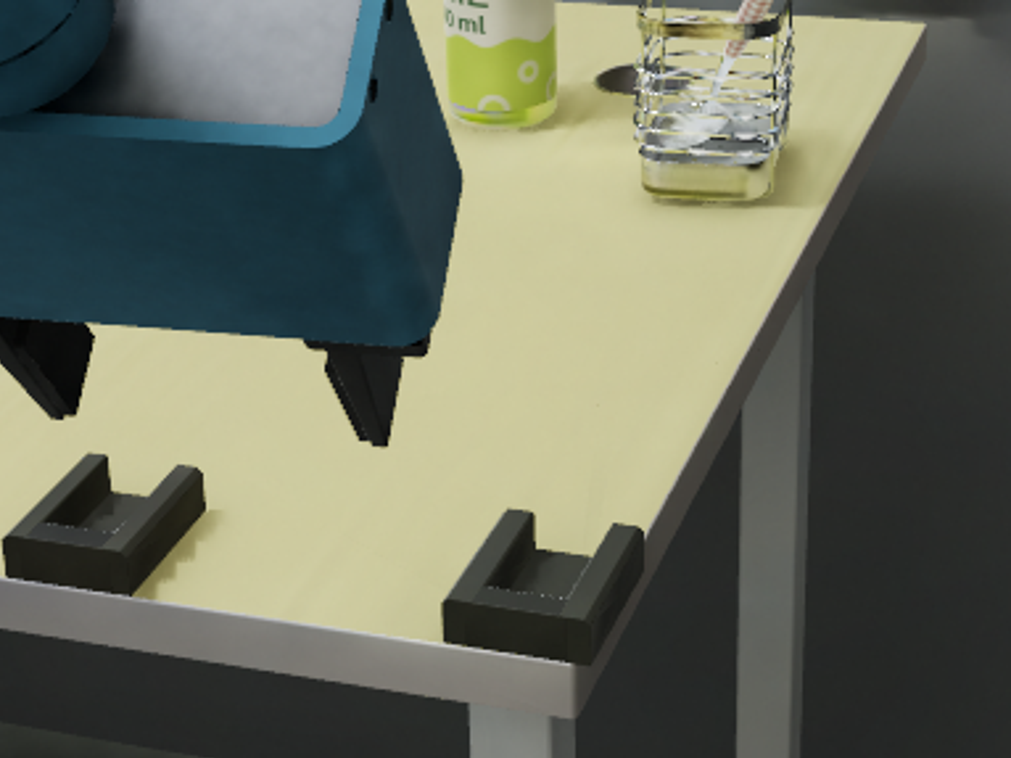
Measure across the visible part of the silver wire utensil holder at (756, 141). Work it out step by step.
Physical size ≈ 10.0 cm
Edge pixels: (714, 19), (714, 200)
Size in pixels = 200 − 19 = 181 px
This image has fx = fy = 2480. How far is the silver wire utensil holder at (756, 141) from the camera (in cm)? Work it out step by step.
Depth = focal length × physical size / size in pixels = 2480 × 10.0 / 181 = 137.0 cm
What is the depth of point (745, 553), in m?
1.71
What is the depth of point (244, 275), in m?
0.49
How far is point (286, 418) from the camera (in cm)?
112.9
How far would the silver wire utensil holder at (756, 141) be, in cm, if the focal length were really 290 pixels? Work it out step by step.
Depth = focal length × physical size / size in pixels = 290 × 10.0 / 181 = 16.0 cm
